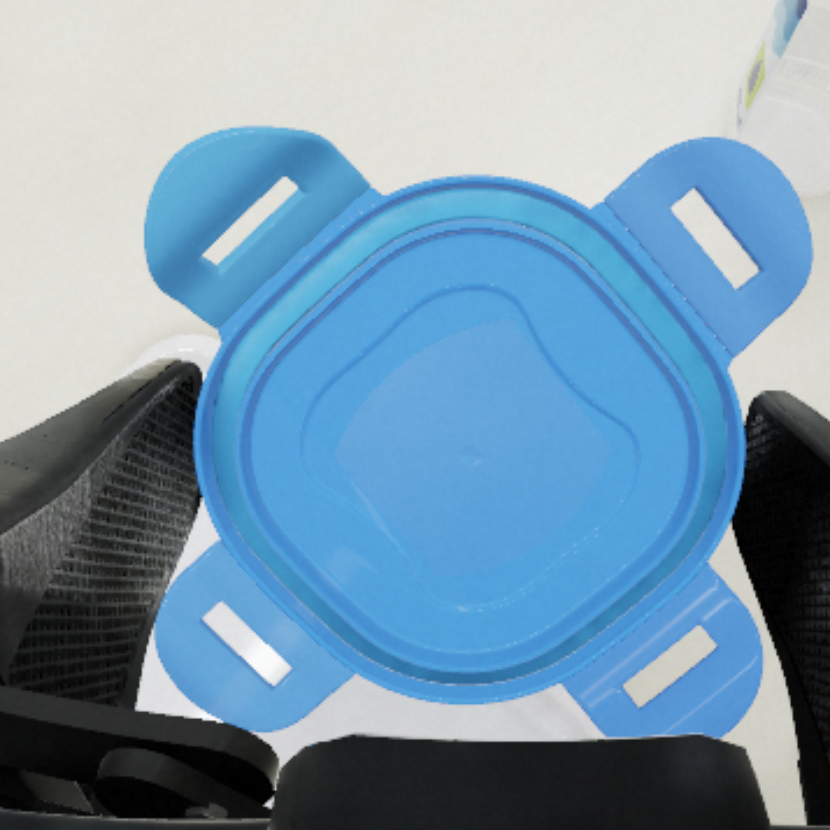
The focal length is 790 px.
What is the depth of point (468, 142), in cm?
35.7
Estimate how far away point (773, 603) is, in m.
0.10
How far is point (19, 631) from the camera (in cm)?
6.1
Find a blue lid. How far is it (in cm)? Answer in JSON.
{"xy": [477, 475], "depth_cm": 12.3}
